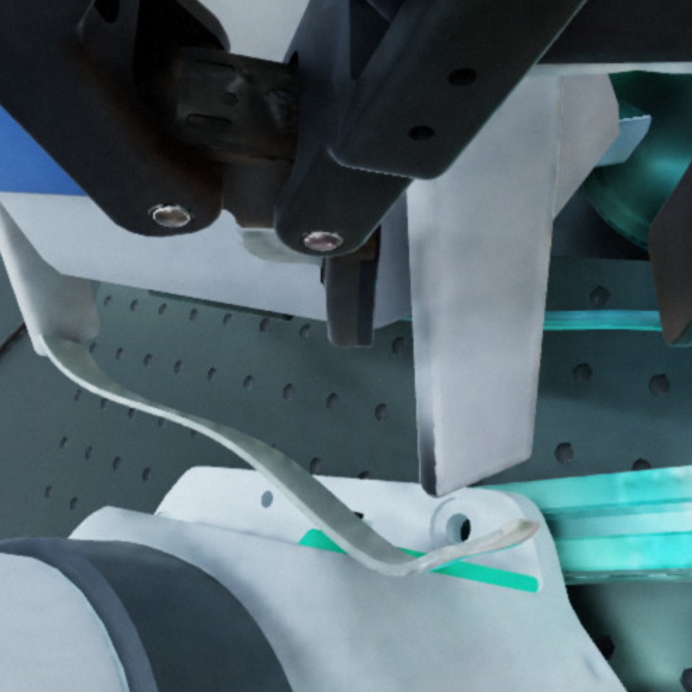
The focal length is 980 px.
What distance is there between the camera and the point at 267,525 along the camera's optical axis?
1.092ft

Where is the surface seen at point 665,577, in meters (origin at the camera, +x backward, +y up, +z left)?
(-0.273, -0.061, -0.084)

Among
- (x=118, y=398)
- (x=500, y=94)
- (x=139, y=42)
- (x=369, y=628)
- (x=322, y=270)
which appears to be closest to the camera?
(x=500, y=94)

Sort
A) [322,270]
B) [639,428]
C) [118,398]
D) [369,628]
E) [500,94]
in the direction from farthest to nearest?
1. [639,428]
2. [118,398]
3. [369,628]
4. [322,270]
5. [500,94]

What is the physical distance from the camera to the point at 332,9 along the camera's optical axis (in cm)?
10.6

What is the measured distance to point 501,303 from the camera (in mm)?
181

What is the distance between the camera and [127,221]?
116 millimetres

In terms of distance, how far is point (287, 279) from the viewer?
0.203m

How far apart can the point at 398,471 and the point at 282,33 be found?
0.218 metres

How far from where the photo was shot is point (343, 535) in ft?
0.647

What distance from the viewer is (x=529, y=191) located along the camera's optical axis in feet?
0.577

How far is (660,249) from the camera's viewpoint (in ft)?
0.541

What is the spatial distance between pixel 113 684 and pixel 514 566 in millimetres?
136

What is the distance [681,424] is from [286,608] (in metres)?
0.142

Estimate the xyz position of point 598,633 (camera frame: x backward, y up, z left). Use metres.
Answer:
(-0.291, -0.081, -0.071)

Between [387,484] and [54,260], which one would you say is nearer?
[54,260]

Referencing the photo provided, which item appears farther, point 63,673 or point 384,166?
point 63,673

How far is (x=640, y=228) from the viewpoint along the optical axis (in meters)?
0.316

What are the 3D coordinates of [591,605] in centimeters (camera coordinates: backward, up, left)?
(-29.5, -7.4, -7.0)

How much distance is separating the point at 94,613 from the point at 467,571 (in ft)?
0.338

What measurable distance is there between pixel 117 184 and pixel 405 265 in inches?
3.53

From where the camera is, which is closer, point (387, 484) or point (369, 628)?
point (369, 628)
